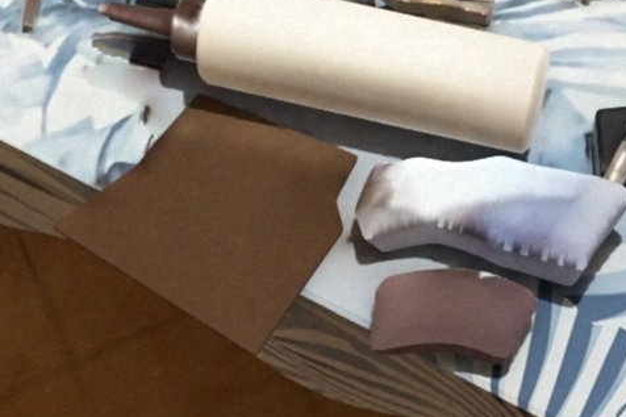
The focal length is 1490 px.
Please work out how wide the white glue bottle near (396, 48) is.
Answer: 5.9 cm
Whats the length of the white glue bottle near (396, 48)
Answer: 18.4 cm
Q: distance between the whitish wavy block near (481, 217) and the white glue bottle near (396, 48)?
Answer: 10.0 cm
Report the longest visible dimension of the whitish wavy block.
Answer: 13.0 cm
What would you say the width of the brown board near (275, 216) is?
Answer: 11.6 cm
